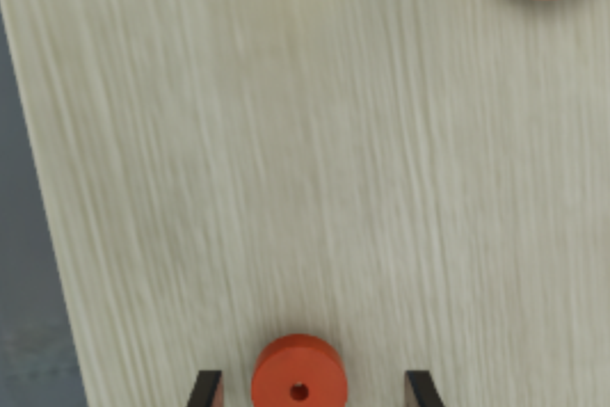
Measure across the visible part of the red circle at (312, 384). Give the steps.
Physical size: about 3.5 cm
Endpoints: (251, 384), (346, 384)
Size in pixels = 346 - 251 = 95 px
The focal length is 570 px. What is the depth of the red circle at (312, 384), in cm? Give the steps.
Depth = focal length * physical size / size in pixels = 570 * 3.5 / 95 = 21.0 cm
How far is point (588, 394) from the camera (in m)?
0.224
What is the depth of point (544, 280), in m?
0.216
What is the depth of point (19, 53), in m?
0.201
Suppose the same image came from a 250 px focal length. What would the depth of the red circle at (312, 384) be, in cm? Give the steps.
Depth = focal length * physical size / size in pixels = 250 * 3.5 / 95 = 9.2 cm
